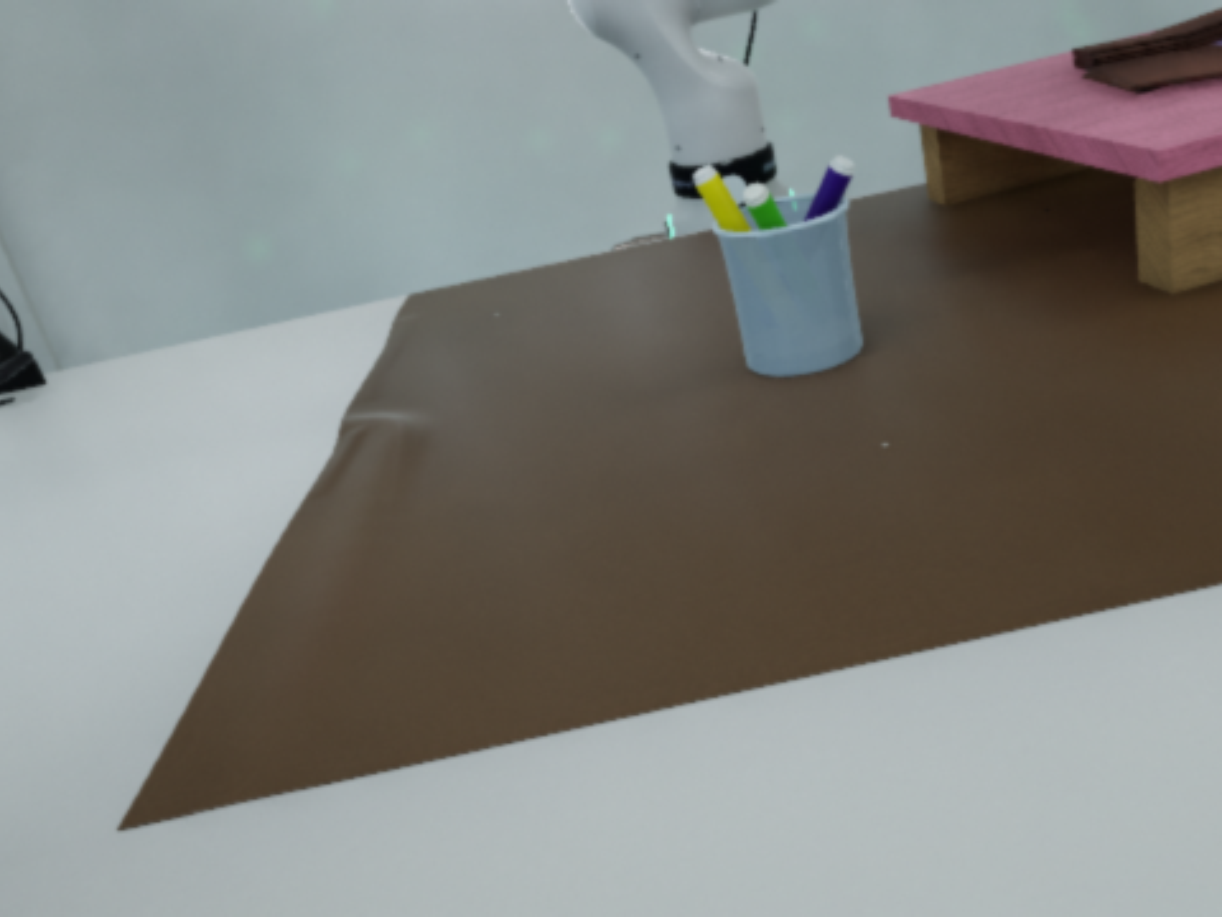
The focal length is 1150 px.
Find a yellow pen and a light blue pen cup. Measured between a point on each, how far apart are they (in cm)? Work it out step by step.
Yellow pen: at (706, 177), depth: about 74.0 cm
Light blue pen cup: at (782, 296), depth: about 74.8 cm
Gap across the image: about 9.0 cm
Depth gap = 74.8 - 74.0 = 0.8 cm
Total distance = sqrt(gap across the image^2 + depth gap^2) = sqrt(9.0^2 + 0.8^2) = 9.0 cm
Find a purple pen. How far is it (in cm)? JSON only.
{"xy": [838, 171], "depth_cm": 74.5}
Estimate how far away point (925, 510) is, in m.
0.57
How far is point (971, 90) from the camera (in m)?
1.04
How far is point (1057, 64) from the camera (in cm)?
107.6
